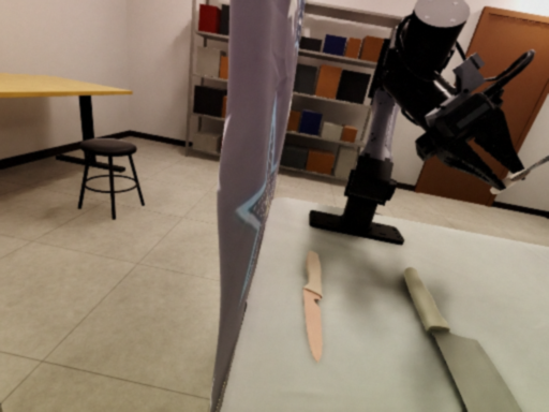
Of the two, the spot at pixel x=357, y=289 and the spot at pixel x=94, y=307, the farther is the spot at pixel x=94, y=307.
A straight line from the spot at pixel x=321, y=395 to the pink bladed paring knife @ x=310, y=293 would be one hundred thirty-seven millimetres long.
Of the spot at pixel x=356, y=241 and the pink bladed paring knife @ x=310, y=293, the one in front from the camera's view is the pink bladed paring knife @ x=310, y=293.
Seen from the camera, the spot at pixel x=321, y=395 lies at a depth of two hundred seventy millimetres.
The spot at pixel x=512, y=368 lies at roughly three hundred forty millimetres from the camera.
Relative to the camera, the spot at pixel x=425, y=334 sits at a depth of three hundred sixty-eight millimetres.
